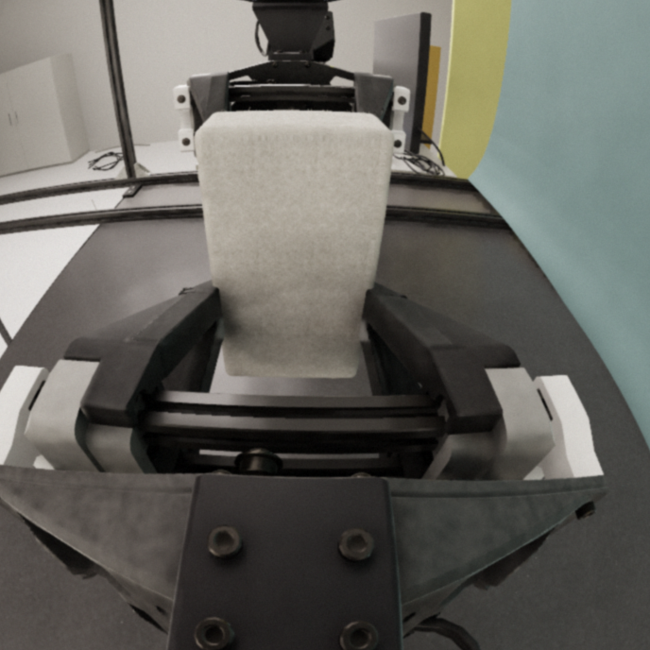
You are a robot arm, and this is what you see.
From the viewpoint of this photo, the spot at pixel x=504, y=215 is 595 mm away.
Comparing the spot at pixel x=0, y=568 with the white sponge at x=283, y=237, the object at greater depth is the spot at pixel x=0, y=568.
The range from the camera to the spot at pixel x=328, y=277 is 130 mm.
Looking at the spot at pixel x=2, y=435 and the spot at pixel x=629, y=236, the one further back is the spot at pixel x=629, y=236.
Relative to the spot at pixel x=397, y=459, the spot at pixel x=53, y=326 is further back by 257 mm.
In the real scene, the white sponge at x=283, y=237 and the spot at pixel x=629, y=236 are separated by 456 mm, point to point.
